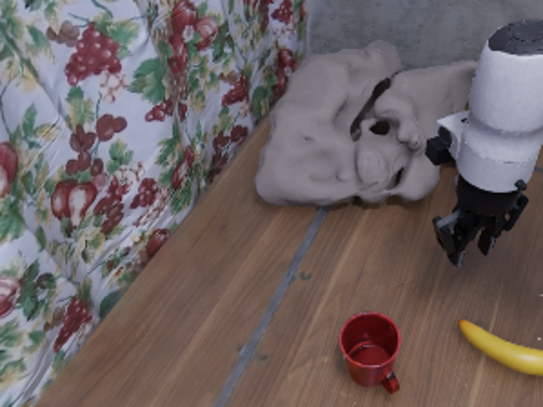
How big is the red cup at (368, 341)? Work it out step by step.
Real size ≈ 11.2 cm
Endpoints: (367, 386), (370, 310)
Size in pixels = √((370 - 367)² + (386 - 310)²) = 76 px
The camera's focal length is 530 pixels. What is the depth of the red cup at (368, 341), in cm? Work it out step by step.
Distance from the camera = focal length × real size / size in pixels = 530 × 11.2 / 76 = 78.1 cm
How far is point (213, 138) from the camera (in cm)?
117.8
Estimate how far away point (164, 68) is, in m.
0.92
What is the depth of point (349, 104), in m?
1.10
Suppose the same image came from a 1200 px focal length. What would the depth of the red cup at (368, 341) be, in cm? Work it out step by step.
Distance from the camera = focal length × real size / size in pixels = 1200 × 11.2 / 76 = 176.8 cm
